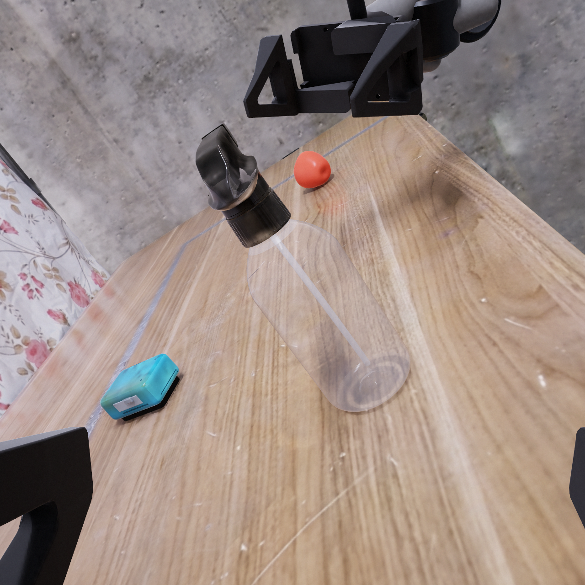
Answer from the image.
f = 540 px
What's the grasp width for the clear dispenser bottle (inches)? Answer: 2.3 in.
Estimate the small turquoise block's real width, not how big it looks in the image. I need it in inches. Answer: 3.0 in.
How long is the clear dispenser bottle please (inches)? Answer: 4.6 in.
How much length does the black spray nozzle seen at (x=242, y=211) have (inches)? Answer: 2.7 in.
